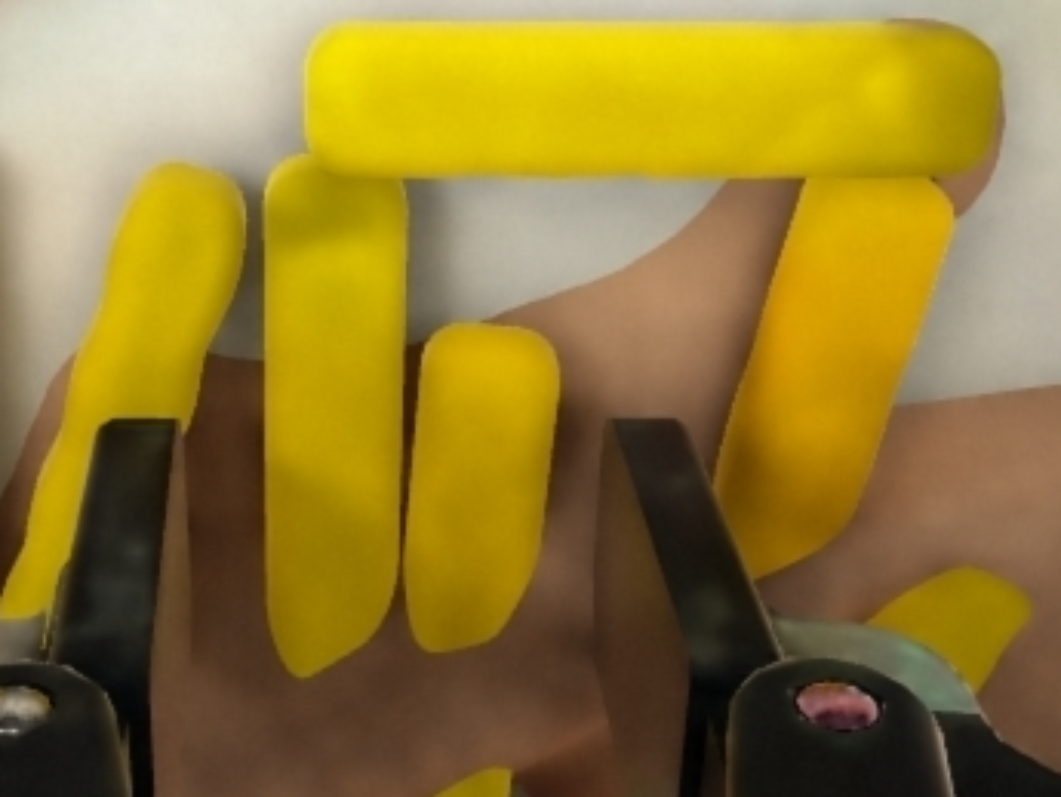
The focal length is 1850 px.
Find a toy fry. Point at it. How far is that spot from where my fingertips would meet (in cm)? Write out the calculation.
Where the fingertips would meet: pixel (387, 516), depth ≈ 15.4 cm
Toy fry: pixel (828, 269), depth ≈ 14.5 cm
Forward = object depth − fingertip depth = 14.5 − 15.4 = -0.9 cm
Right of the fingertips ≈ 3.4 cm
Down from the fingertips ≈ -2.0 cm
Straight-line distance = √(forward² + right² + down²) = √((-0.9)² + 3.4² + (-2.0)²) = 4.0 cm
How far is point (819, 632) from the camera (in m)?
0.123
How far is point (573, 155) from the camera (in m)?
0.140
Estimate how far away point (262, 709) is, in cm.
16.0
